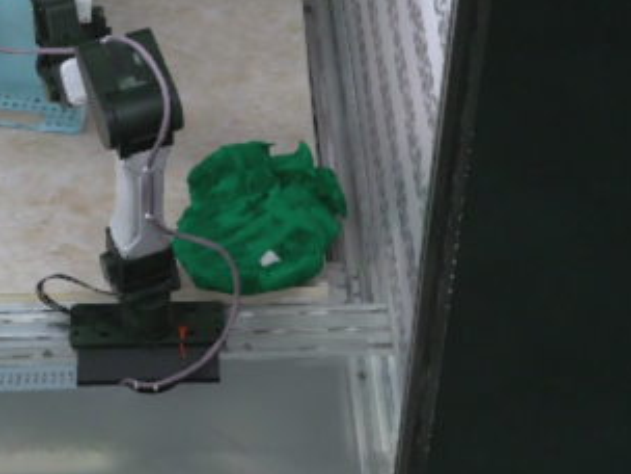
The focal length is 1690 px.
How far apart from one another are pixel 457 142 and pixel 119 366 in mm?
705

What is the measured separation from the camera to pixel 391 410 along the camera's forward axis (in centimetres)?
212.6

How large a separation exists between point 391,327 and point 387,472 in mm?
230

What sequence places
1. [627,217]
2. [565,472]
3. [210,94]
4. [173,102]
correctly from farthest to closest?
[627,217]
[565,472]
[210,94]
[173,102]

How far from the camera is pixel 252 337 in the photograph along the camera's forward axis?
7.167ft

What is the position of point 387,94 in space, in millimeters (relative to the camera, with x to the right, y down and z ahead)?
(93, -185, 2200)

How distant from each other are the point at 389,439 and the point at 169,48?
0.789 meters

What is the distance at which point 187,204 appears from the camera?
234.4 cm

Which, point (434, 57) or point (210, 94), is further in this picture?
point (210, 94)

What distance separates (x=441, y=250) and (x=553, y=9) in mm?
2311

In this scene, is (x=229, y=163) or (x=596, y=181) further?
(x=596, y=181)

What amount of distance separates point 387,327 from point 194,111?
48.4 centimetres

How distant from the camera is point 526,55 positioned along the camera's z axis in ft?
12.441

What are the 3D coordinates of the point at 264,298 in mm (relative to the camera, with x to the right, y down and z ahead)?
(-68, 82, 2258)

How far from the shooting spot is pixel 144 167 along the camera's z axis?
192.9cm

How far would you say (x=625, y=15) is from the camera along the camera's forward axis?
12.794 feet

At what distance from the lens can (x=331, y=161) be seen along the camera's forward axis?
2.493 meters

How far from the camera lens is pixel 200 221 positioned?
2286 millimetres

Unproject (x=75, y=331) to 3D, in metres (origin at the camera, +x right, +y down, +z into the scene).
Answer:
(-0.307, 0.121, 2.150)

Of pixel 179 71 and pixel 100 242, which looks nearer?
pixel 100 242

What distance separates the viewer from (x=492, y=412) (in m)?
3.099

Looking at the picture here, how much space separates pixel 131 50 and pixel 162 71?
60 millimetres

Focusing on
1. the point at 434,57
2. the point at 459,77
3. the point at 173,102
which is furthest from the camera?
the point at 173,102
